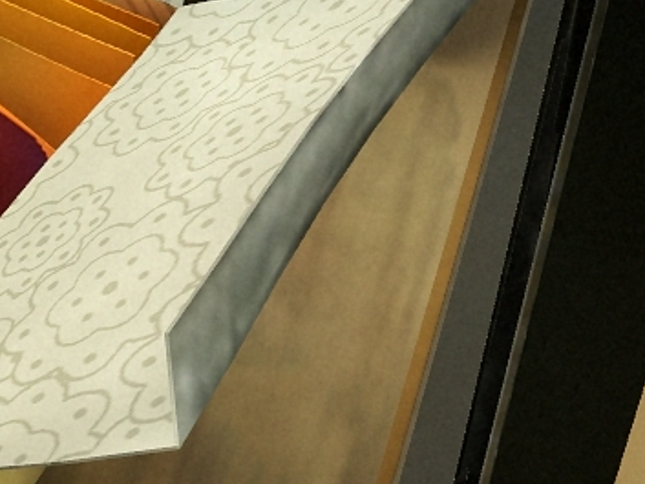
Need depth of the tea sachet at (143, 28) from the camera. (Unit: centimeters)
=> 35.6 centimeters
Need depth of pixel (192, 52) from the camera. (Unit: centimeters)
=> 33.8 centimeters
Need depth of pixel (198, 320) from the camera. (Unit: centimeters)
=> 24.4 centimeters
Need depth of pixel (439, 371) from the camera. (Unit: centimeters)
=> 142.8 centimeters
